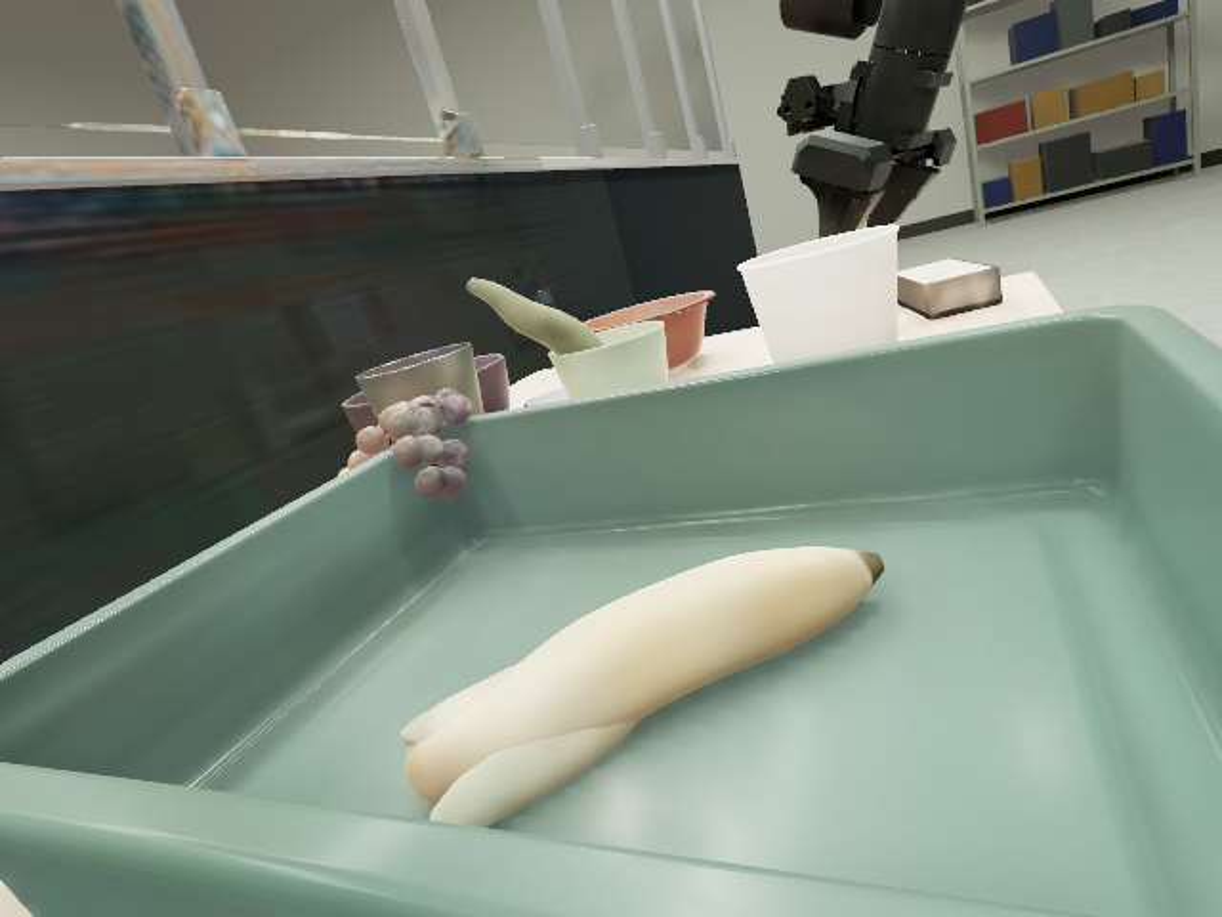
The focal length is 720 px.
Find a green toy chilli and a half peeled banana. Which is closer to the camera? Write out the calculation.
Green toy chilli: pixel (583, 339), depth ≈ 45.9 cm
Half peeled banana: pixel (655, 639), depth ≈ 21.1 cm
Compare the depths: 21.1 < 45.9
Closer to the camera: half peeled banana
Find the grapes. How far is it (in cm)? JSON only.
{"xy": [457, 407], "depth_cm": 38.6}
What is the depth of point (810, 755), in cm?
18.8
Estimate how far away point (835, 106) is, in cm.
55.5
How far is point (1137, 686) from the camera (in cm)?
18.2
